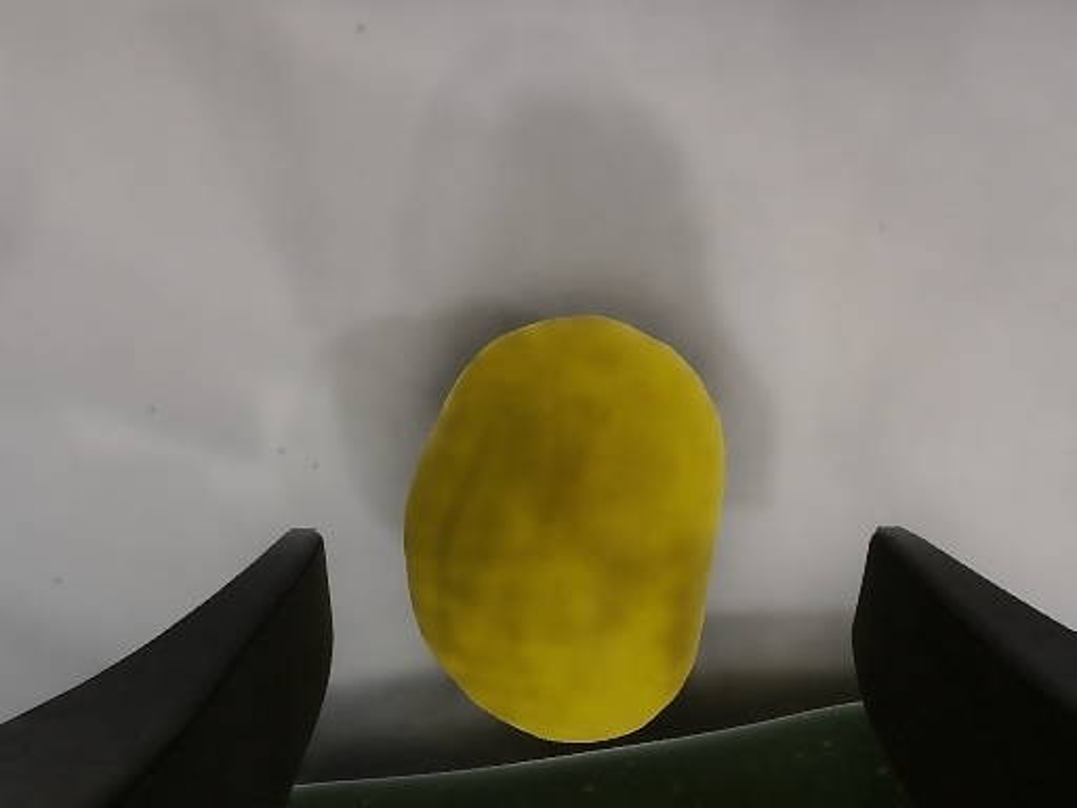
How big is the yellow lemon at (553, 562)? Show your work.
Physical size ≈ 6.0 cm
Edges: (527, 732), (593, 315)
Size in the image = √((593 − 527)² + (732 − 315)²) = 422 px
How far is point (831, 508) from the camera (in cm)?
14.7
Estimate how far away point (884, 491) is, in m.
0.144
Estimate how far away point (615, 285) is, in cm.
13.8
